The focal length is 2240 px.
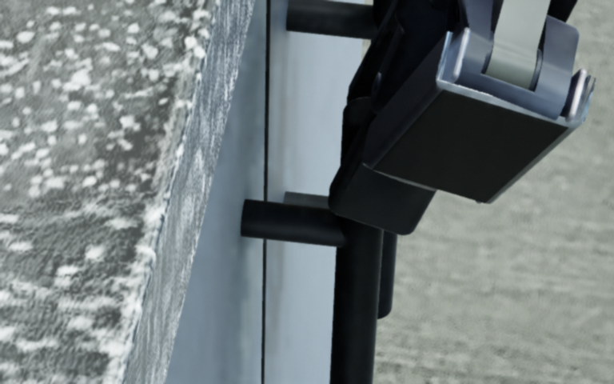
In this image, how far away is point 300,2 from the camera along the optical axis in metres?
0.612

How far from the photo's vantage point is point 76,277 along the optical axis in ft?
1.030

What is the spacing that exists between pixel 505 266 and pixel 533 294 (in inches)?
1.16

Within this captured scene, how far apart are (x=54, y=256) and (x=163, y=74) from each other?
0.041 m

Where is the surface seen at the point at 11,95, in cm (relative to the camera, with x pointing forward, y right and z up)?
(34.0, -4.5, 1.5)

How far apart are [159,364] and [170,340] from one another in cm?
1.0

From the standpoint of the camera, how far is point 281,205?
558 mm

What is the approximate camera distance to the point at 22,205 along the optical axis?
0.324 meters

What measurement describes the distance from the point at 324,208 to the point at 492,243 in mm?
962

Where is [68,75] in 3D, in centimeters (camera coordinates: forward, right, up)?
(34.3, -3.7, 1.8)

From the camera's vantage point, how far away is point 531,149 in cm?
45.2

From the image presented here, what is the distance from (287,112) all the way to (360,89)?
99 millimetres

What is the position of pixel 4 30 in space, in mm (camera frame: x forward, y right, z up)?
(350, -47, 25)

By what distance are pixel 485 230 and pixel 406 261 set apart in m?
0.063

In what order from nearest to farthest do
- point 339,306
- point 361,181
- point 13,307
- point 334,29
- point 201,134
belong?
point 13,307, point 201,134, point 361,181, point 339,306, point 334,29

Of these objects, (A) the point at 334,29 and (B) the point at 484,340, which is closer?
(A) the point at 334,29

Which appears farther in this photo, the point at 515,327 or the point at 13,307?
the point at 515,327

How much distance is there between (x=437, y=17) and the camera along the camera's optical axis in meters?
0.479

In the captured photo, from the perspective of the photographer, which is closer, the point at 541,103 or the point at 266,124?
the point at 541,103

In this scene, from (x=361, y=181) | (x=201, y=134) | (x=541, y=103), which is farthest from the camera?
(x=361, y=181)

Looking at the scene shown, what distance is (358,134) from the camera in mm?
517

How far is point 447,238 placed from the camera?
151.4cm

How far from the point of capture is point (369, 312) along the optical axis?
22.56 inches
